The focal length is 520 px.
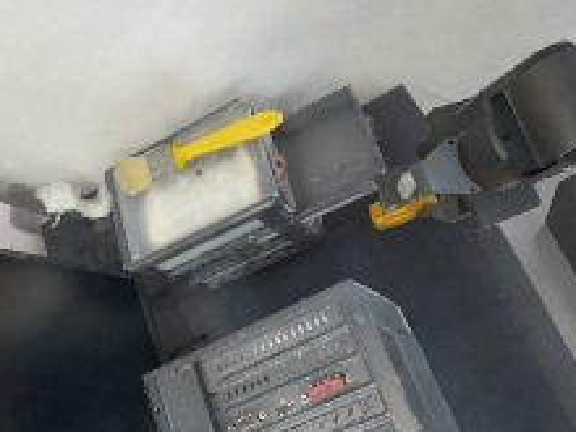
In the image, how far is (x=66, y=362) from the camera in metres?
0.445

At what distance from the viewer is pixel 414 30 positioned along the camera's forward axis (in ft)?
2.024

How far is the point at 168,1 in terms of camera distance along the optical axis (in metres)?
0.445

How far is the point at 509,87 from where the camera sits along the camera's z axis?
34.8 centimetres

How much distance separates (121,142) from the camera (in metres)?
0.589

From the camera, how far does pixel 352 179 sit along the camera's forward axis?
0.607 meters

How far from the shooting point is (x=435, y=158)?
0.399 m

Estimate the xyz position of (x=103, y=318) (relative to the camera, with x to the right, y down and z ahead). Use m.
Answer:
(-0.187, 0.107, 0.522)

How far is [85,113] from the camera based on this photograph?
52.5 centimetres

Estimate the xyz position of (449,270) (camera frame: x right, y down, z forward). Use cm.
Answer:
(18.7, 6.8, 60.2)

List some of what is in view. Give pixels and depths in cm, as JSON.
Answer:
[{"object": "yellow paintbrush", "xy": [153, 166], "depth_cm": 56.2}]
